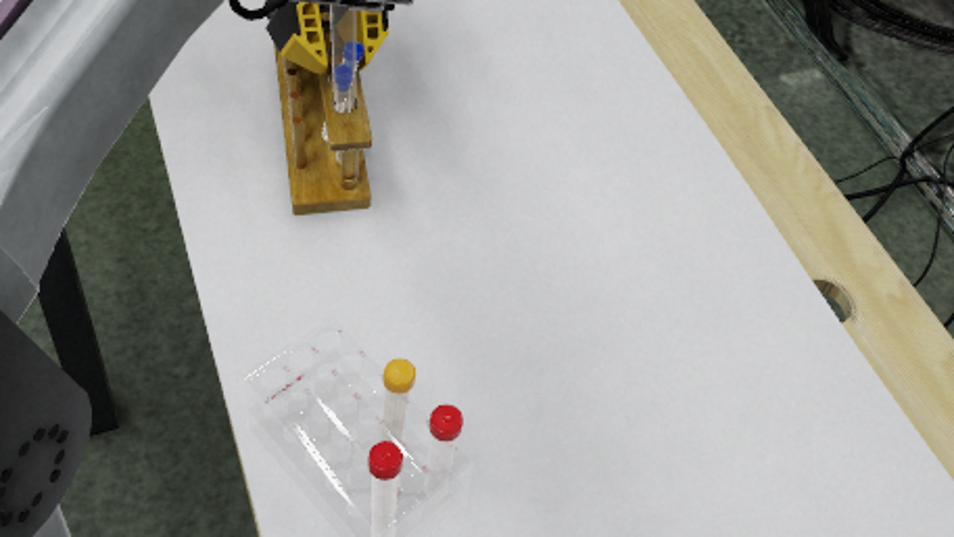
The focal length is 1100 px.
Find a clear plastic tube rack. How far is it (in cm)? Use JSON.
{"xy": [305, 387], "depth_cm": 75.2}
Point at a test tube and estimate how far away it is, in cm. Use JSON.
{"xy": [343, 80], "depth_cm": 73.3}
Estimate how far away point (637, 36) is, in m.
1.167
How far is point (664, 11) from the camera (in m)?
1.235
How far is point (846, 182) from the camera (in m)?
1.889
